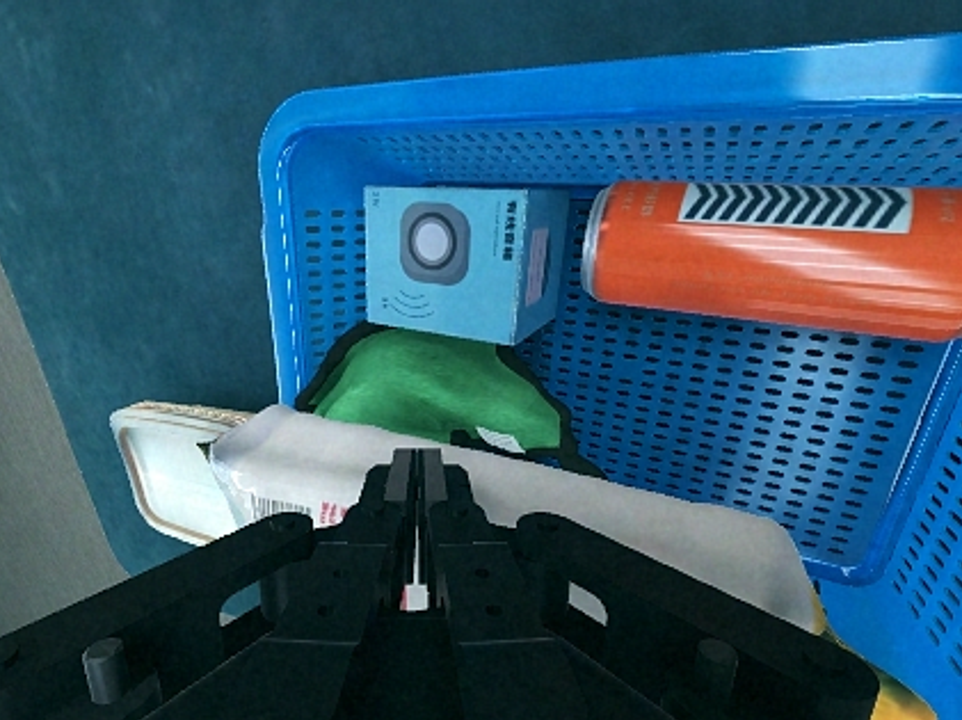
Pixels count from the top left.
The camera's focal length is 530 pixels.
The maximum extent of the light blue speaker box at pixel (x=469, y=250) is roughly 10.8 cm.
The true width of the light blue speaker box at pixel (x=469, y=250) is 7.0 cm.
